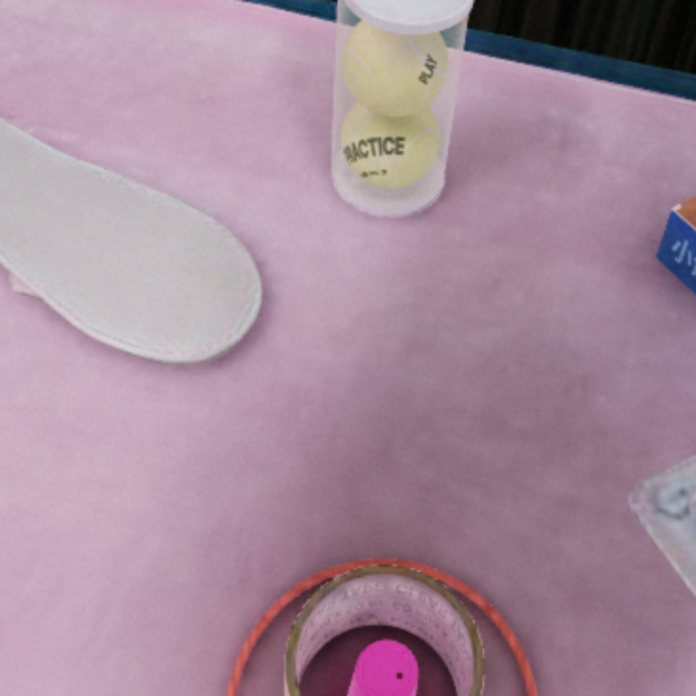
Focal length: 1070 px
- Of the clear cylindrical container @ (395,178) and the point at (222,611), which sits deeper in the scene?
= clear cylindrical container @ (395,178)
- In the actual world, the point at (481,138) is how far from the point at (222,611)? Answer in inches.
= 14.6
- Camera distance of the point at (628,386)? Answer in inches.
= 24.7
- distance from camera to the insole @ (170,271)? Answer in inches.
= 25.5
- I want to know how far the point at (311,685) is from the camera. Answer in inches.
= 20.7
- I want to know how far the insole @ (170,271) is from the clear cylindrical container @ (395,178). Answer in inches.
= 5.9
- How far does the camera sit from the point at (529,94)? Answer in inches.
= 30.3
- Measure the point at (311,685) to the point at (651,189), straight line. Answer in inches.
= 15.7
